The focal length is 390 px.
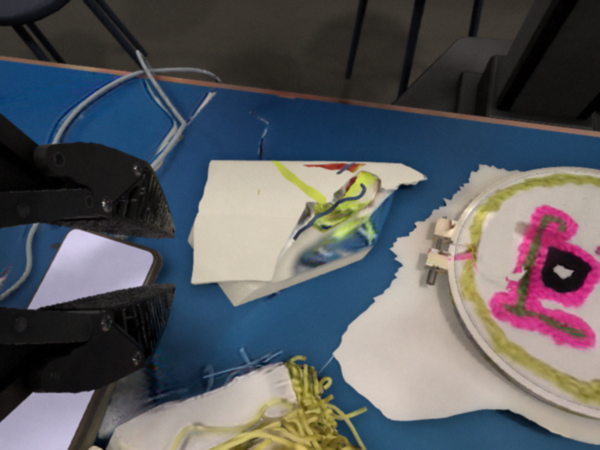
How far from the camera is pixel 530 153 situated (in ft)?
0.930

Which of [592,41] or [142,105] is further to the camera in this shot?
[592,41]

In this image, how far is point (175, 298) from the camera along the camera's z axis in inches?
10.91

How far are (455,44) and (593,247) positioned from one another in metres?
0.779

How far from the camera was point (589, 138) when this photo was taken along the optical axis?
0.925ft

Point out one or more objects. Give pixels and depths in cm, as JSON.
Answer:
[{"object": "white charging cable", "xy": [157, 162], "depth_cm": 28.0}, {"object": "white cloth", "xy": [245, 407], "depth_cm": 21.6}]

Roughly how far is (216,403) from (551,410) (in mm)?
186

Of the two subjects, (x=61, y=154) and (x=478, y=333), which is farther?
(x=478, y=333)

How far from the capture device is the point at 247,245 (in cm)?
27.2

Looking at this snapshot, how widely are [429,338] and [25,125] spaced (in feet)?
1.255

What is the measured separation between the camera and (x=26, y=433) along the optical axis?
22.3 centimetres

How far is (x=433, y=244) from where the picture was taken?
0.266 metres

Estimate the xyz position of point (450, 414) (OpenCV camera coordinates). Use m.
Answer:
(0.086, 0.109, 0.221)

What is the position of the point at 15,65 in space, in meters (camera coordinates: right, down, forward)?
(-0.278, -0.156, 0.376)

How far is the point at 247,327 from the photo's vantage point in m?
0.264

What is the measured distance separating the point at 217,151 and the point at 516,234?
0.744ft

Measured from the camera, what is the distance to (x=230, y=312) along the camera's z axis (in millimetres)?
269
